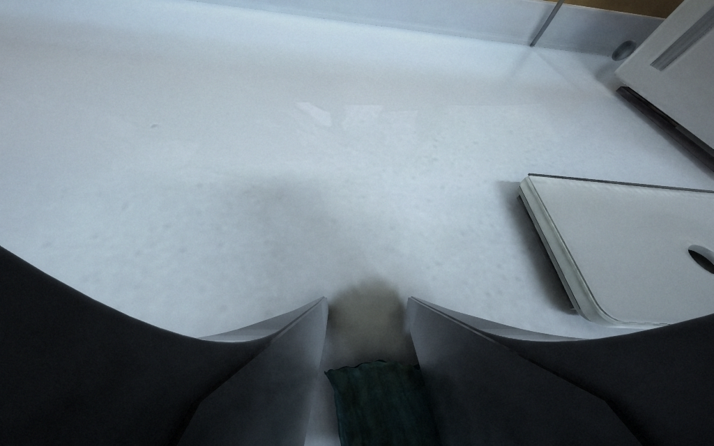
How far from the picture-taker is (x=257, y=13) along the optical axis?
0.33 metres

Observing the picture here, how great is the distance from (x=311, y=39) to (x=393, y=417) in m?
0.40

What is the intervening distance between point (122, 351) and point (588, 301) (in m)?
0.17

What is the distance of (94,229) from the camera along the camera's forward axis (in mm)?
129

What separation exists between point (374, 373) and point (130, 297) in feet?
0.42

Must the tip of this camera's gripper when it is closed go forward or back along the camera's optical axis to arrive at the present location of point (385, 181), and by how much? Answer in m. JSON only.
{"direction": "forward", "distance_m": 0.058}

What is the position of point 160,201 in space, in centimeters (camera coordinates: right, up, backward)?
(-12.9, 1.4, -14.3)

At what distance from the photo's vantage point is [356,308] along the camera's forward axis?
4.73 inches

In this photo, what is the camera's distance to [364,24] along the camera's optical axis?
34.9 cm

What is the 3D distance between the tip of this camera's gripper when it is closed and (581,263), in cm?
12.1

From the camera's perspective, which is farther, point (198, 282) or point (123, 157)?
point (123, 157)

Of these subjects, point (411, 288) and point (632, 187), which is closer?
point (411, 288)

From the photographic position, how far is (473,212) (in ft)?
0.54

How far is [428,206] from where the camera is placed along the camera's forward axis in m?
0.16

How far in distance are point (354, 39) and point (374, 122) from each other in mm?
196

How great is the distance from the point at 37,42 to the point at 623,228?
1.794ft

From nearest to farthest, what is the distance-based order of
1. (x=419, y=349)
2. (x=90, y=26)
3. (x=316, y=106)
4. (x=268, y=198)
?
(x=419, y=349), (x=268, y=198), (x=316, y=106), (x=90, y=26)

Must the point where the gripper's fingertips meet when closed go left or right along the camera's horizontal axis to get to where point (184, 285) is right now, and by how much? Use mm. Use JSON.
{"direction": "left", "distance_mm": 99}

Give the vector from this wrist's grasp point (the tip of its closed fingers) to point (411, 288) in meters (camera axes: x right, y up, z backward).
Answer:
(0.027, 0.004, -0.014)

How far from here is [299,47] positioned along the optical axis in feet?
0.93

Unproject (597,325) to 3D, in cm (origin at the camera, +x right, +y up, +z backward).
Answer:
(14.1, -6.0, -12.8)

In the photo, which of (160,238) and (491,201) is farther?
(491,201)

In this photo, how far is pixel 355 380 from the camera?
9.0cm

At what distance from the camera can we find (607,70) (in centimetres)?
34.7

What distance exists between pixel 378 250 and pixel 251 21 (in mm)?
387

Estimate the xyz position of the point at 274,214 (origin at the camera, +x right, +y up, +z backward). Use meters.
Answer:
(-0.055, 0.005, -0.146)

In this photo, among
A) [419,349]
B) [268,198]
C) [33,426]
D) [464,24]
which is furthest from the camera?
[464,24]
